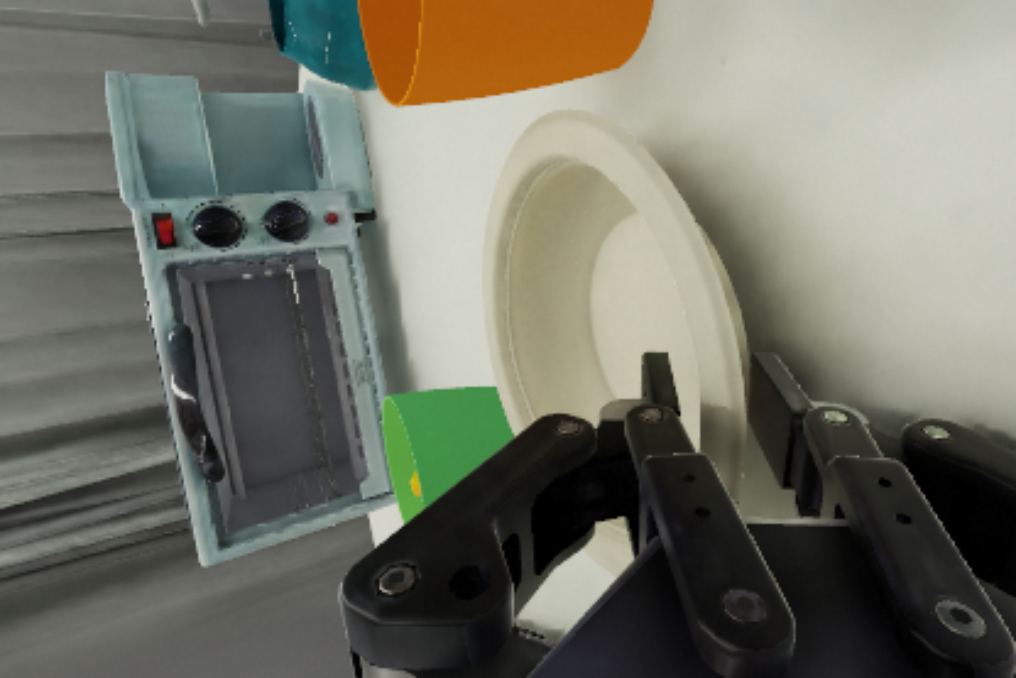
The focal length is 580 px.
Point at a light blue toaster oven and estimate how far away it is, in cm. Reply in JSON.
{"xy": [297, 407], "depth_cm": 53.7}
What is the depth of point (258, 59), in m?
1.170
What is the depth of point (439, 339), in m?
0.485
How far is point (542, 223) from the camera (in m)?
0.237
